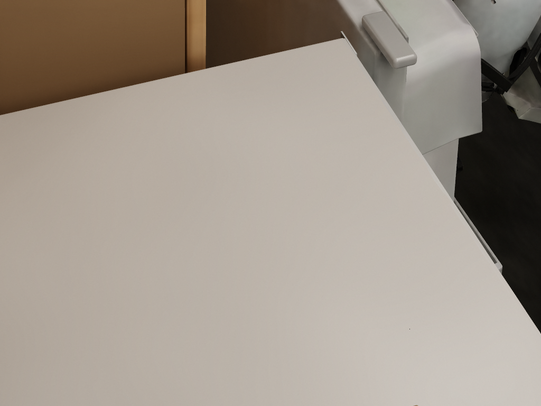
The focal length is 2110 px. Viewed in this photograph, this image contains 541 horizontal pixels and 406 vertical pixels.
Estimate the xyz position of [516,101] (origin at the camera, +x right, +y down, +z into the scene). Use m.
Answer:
(0.269, -0.110, 2.301)

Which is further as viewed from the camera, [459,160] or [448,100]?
[459,160]

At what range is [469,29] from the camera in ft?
6.705

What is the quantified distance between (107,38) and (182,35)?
0.072 meters

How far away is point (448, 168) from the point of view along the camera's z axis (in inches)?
83.92

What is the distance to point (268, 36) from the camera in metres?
2.226

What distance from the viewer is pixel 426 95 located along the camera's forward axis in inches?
80.34

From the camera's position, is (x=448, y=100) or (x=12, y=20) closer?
(x=12, y=20)

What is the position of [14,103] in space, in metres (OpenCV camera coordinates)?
(-0.232, -0.090, 1.909)

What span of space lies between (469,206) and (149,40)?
2485 mm

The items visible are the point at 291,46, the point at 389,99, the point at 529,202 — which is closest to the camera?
the point at 389,99

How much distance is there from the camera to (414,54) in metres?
1.913

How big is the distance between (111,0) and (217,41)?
21.38 inches

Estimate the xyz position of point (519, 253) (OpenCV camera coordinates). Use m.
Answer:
(0.500, 0.101, 4.239)

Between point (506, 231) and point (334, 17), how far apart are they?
232.4 centimetres

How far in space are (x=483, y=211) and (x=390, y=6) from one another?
2295 millimetres

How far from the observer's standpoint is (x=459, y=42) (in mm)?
2035

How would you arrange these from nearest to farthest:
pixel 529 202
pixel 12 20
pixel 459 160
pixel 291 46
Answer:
pixel 12 20 < pixel 291 46 < pixel 459 160 < pixel 529 202

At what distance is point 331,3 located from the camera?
201.1cm

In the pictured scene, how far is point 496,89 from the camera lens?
7.474 ft

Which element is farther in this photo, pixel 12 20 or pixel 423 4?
pixel 423 4

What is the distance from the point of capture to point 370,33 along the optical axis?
1.944 metres

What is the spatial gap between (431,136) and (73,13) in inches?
16.14
